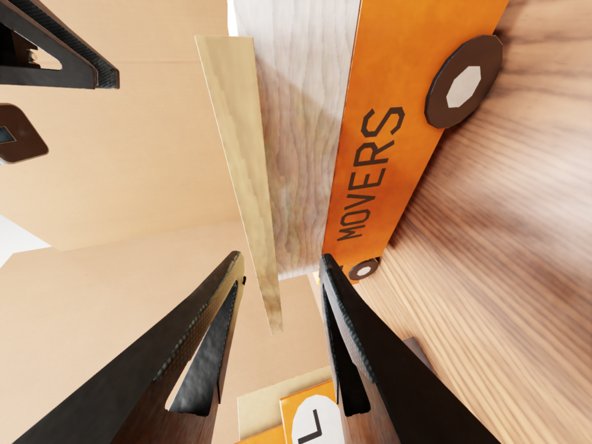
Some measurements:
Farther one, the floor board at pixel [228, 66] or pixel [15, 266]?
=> pixel [15, 266]
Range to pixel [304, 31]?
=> 6.3 cm
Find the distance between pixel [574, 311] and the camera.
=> 8.0 cm
